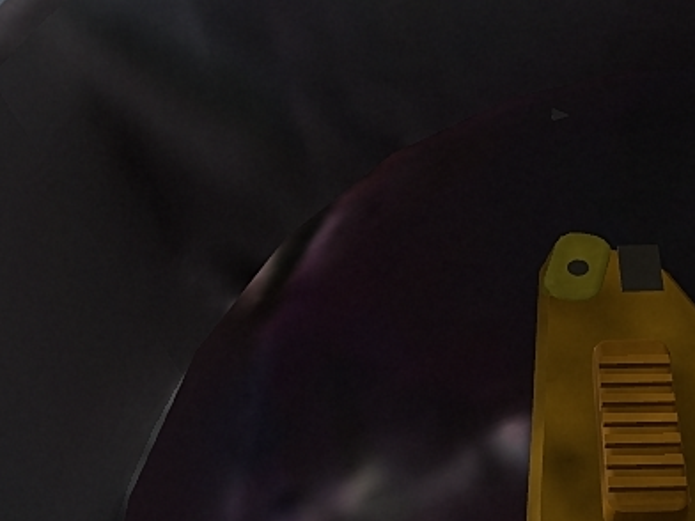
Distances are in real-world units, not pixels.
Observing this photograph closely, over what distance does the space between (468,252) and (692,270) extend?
34mm

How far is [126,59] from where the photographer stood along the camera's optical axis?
6.52 inches

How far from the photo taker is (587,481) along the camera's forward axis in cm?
13.8

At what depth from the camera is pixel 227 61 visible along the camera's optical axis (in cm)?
18.1

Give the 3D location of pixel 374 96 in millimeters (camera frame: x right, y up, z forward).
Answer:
(5, 30, 207)

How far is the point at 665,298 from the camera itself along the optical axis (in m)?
0.16

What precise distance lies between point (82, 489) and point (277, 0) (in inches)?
3.10

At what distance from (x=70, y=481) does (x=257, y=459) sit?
30 mm

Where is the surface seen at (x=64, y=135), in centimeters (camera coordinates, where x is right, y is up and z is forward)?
(-3.7, 1.7, 16.1)

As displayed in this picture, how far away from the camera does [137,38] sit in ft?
0.54

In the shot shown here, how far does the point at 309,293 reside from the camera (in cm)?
18.4

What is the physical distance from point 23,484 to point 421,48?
0.10 meters

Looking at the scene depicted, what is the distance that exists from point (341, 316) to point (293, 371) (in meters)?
0.01

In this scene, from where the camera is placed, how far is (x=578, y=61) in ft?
0.72

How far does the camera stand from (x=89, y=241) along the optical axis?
172mm

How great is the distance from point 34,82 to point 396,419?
2.56 inches

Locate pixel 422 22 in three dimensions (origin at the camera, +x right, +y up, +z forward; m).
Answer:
(0.013, 0.042, 0.201)

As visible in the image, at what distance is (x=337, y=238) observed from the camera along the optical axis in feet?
0.63
